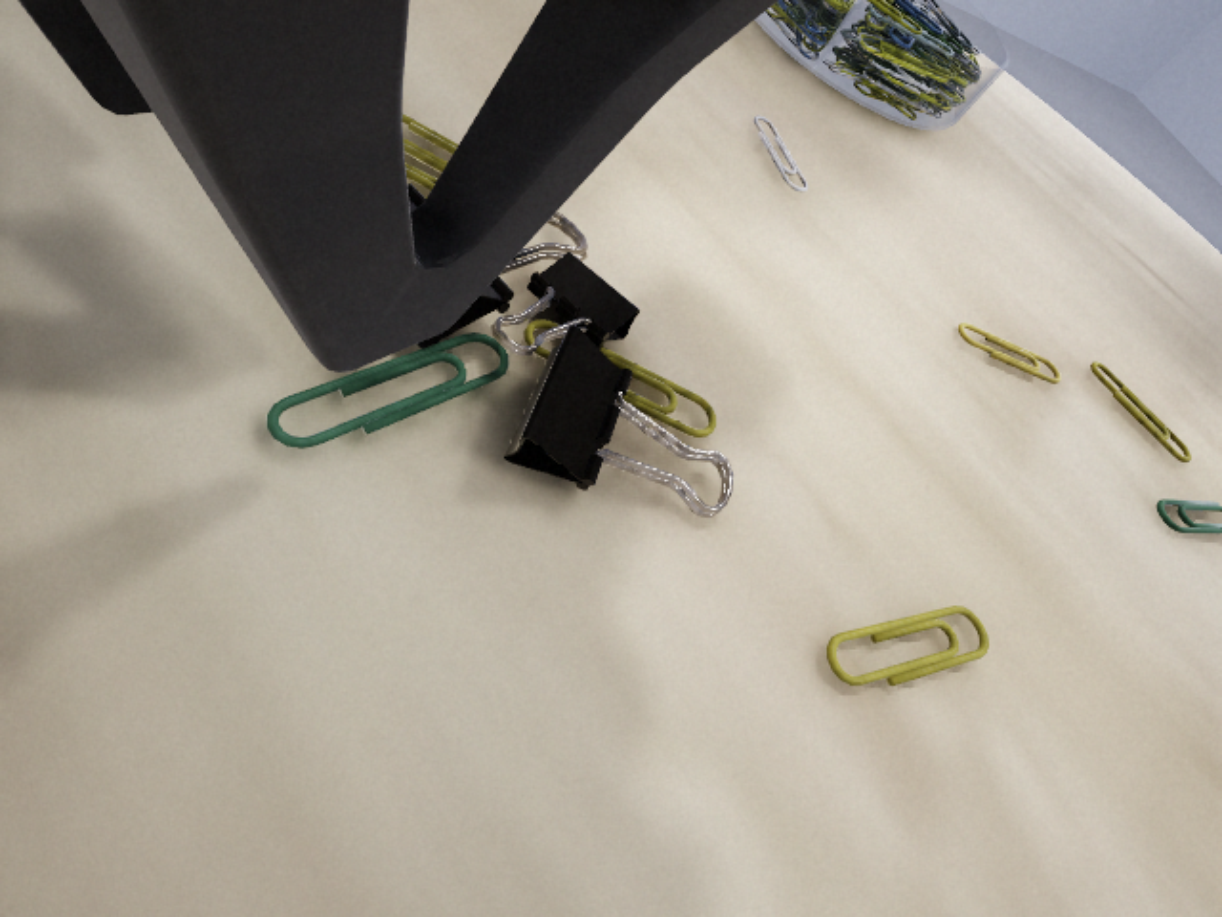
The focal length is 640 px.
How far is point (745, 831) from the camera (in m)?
0.073
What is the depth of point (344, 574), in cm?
7.1
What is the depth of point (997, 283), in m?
0.179
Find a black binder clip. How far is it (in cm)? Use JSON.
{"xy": [581, 423], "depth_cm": 8.6}
